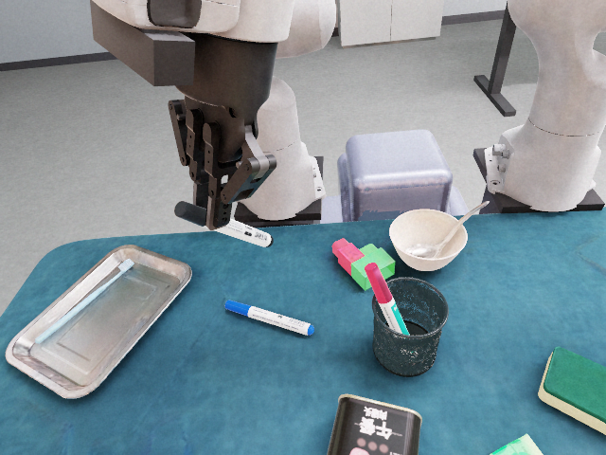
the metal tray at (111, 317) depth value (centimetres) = 62
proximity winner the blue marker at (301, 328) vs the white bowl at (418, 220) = blue marker
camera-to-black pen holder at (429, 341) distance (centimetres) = 46
